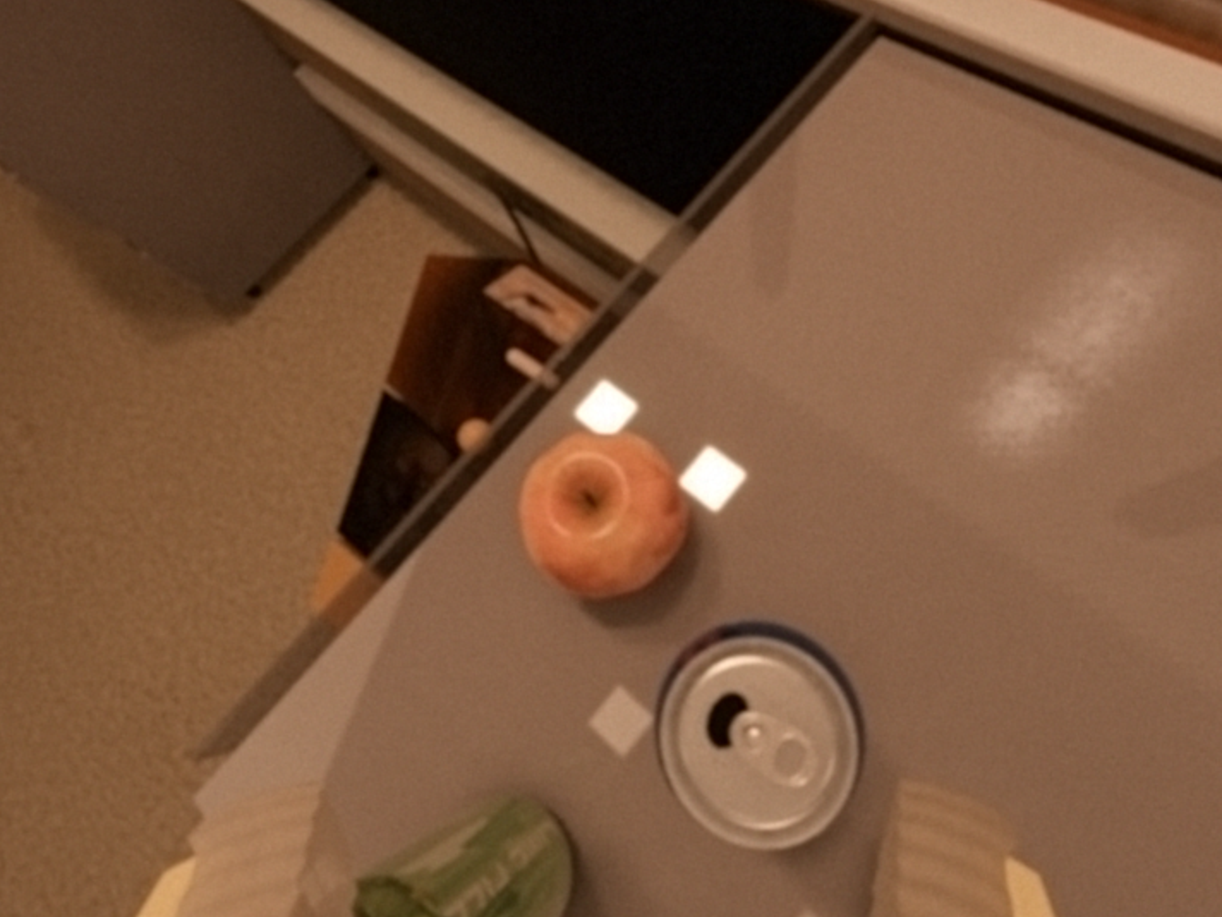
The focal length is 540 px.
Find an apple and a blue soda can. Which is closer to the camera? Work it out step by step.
Apple: pixel (627, 493), depth: about 23.2 cm
Blue soda can: pixel (795, 742), depth: about 15.2 cm
Compare the depths: 15.2 < 23.2
Closer: blue soda can
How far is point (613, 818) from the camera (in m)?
0.26
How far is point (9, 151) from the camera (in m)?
1.03
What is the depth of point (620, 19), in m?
0.55
